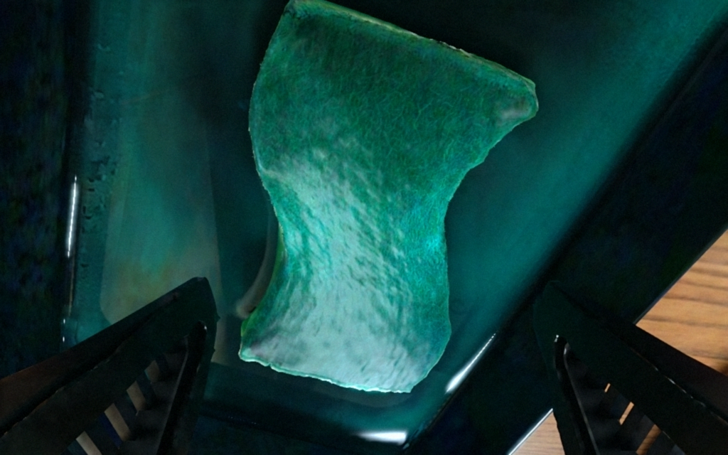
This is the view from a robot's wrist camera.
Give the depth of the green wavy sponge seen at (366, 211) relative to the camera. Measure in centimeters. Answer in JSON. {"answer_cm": 10.9}
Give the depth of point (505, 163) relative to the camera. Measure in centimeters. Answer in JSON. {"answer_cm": 12.6}
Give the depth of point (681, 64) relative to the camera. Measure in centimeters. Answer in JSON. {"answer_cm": 11.2}
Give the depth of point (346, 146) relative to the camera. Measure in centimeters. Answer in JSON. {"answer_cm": 10.0}
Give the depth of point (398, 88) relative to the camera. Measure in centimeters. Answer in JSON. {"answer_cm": 9.5}
